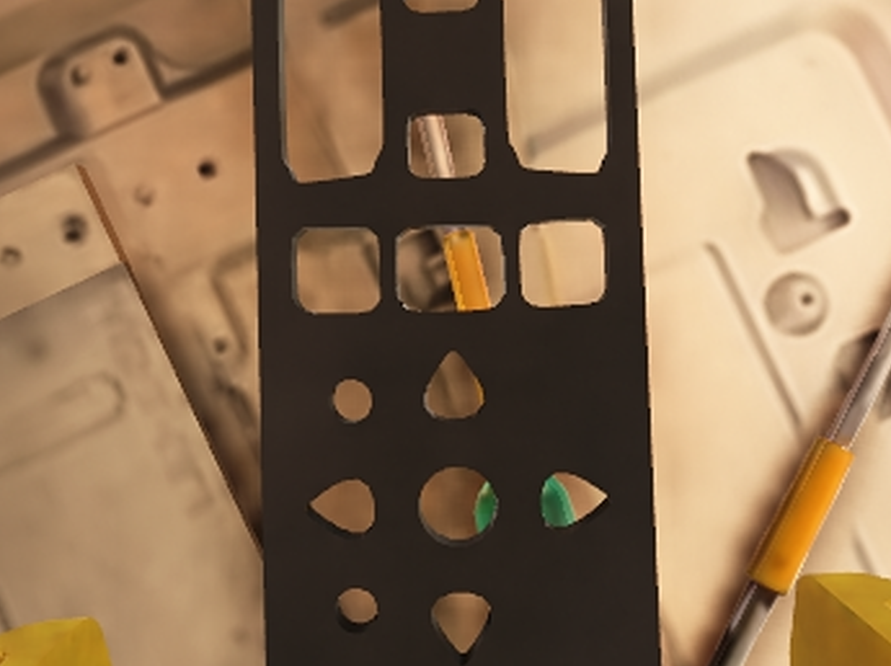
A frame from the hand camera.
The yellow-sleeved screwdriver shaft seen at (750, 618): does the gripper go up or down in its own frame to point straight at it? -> down
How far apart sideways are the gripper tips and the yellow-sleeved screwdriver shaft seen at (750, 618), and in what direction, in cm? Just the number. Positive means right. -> 7.0
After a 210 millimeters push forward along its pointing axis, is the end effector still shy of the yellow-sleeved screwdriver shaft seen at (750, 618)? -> No
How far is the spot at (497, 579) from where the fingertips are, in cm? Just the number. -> 2.3
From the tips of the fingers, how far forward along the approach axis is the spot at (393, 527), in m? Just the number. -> 0.023
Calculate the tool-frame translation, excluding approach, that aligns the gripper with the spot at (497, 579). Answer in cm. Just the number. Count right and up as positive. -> (0.7, -1.1)
